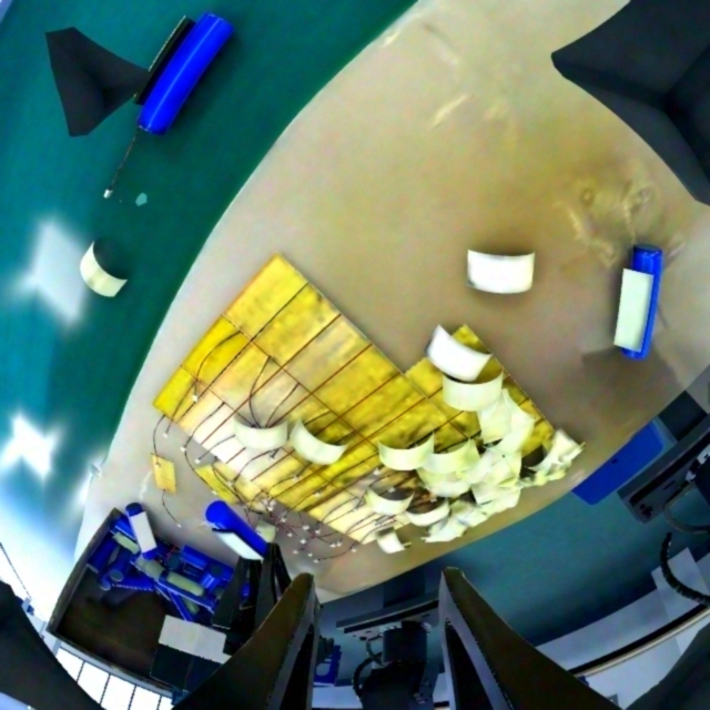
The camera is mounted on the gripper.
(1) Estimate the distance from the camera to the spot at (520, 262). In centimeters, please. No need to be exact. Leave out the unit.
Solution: 15
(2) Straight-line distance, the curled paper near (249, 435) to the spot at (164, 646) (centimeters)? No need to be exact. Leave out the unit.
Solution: 15
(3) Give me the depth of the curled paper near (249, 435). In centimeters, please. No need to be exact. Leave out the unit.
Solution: 21
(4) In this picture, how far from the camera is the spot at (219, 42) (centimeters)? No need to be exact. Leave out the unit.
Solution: 12
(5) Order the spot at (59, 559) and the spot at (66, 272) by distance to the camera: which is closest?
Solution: spot at (66, 272)
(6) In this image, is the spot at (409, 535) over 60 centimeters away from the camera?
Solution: No.
